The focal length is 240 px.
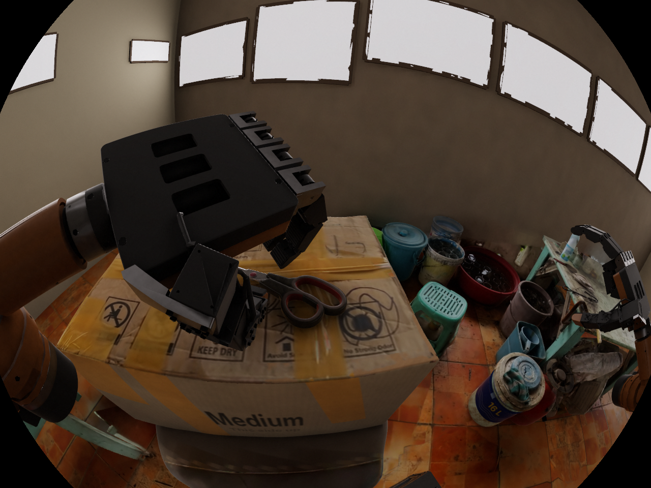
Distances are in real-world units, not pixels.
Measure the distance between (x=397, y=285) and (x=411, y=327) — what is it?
6.7cm

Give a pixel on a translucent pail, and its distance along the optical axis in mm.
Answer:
[442, 225], 1854 mm

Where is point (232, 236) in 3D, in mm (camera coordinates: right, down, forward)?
(-54, -5, 134)

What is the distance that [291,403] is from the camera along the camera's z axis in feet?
0.671

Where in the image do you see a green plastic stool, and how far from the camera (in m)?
(439, 341), 1.111 m

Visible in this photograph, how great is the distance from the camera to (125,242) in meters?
0.098

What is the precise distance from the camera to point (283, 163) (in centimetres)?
17.4

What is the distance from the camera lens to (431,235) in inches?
69.41

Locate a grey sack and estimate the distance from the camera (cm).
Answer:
[572, 361], 67.0 cm

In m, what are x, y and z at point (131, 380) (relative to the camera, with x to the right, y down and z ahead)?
(-0.203, 0.143, 0.165)

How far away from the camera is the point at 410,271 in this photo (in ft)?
5.364

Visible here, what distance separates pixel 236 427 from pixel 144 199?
30.1cm

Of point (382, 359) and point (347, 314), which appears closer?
point (382, 359)

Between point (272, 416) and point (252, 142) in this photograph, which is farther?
point (272, 416)

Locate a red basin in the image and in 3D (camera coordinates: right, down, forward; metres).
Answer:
[472, 291], at (1.059, 0.342, 1.495)

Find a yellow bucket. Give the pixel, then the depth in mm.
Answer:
(446, 271), 1494 mm

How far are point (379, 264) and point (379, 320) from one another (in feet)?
0.322

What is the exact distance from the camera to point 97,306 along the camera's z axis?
0.649 feet

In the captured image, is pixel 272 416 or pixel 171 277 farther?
pixel 272 416

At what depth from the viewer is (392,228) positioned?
1635 millimetres

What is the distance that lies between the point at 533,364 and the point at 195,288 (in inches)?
51.94

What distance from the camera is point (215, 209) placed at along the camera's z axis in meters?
0.132
